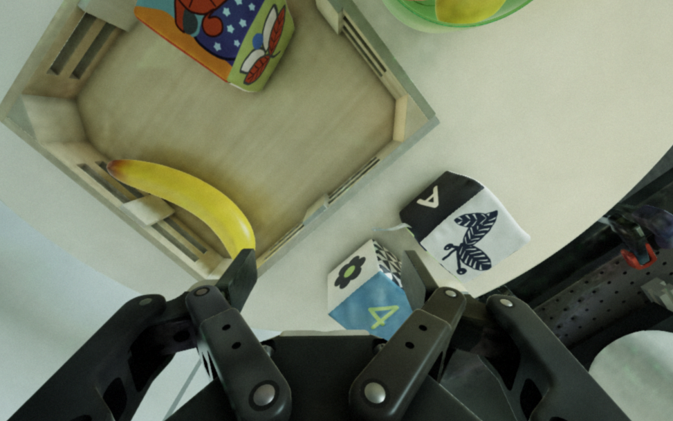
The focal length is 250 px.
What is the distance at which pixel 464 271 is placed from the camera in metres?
0.252

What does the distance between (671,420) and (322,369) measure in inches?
21.17

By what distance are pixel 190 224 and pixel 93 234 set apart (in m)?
0.136

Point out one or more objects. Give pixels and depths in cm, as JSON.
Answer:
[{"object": "banana", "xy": [192, 200], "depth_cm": 26.6}]

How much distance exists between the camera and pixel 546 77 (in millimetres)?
264

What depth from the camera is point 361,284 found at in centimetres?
25.3

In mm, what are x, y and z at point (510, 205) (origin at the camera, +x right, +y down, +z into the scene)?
(213, -6, 307)

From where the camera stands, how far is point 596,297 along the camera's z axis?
412 millimetres

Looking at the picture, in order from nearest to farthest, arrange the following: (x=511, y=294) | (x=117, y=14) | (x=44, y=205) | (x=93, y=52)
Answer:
(x=117, y=14) → (x=93, y=52) → (x=44, y=205) → (x=511, y=294)

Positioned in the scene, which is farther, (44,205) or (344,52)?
(44,205)

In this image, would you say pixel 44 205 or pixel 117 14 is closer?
pixel 117 14

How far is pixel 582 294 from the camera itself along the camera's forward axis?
1.347 ft

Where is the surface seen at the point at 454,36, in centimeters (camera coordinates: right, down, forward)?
(12.0, -17.5, 25.4)

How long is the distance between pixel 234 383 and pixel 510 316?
0.090 meters

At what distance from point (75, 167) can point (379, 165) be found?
30.3 cm

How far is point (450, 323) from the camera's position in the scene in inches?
3.37

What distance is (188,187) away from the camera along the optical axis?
26.5 centimetres

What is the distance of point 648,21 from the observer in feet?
0.816
